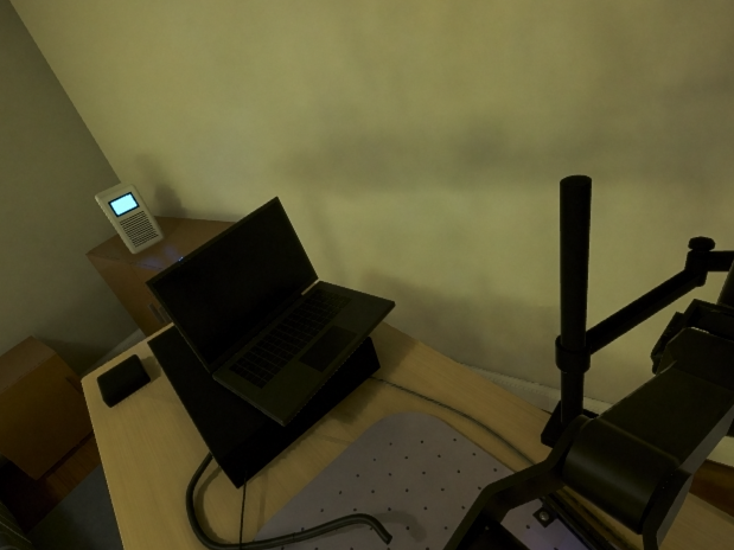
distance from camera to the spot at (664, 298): 60.9 cm.
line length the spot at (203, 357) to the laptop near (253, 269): 20.8 cm.
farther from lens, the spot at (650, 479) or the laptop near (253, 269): The laptop near (253, 269).
